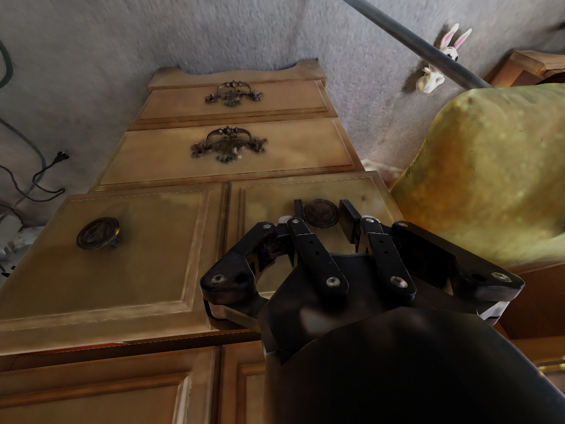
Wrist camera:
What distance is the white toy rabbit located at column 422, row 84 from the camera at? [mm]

517 millimeters

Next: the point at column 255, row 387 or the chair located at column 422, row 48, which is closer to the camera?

the point at column 255, row 387

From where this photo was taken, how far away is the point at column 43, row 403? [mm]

129 millimeters

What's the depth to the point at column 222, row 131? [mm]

276 millimeters

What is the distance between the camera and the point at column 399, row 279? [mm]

77 millimeters

